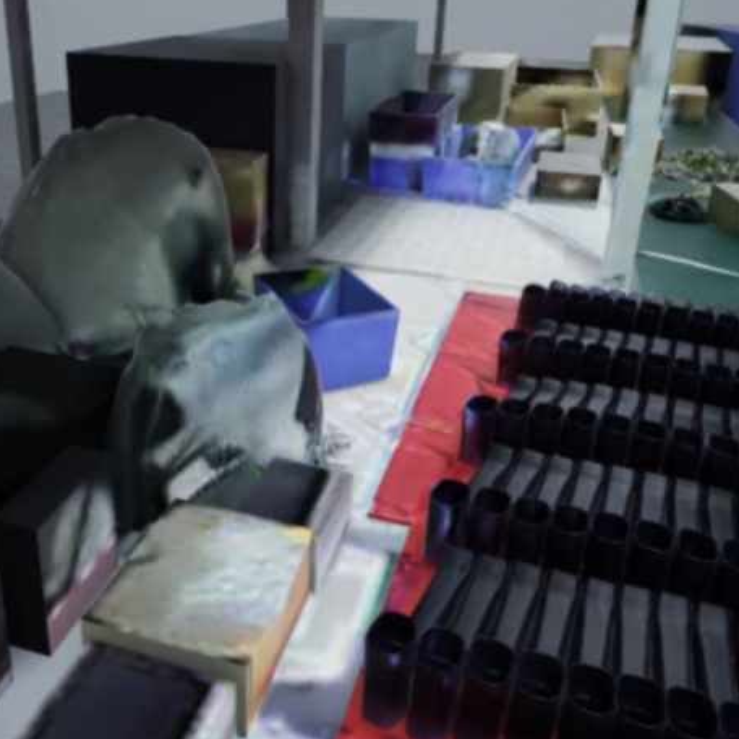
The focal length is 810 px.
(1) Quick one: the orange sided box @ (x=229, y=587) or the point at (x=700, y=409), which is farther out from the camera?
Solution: the point at (x=700, y=409)
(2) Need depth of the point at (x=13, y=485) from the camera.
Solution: 550 millimeters
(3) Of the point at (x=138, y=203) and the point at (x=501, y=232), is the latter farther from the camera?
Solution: yes
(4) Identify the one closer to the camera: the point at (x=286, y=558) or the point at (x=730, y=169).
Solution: the point at (x=286, y=558)
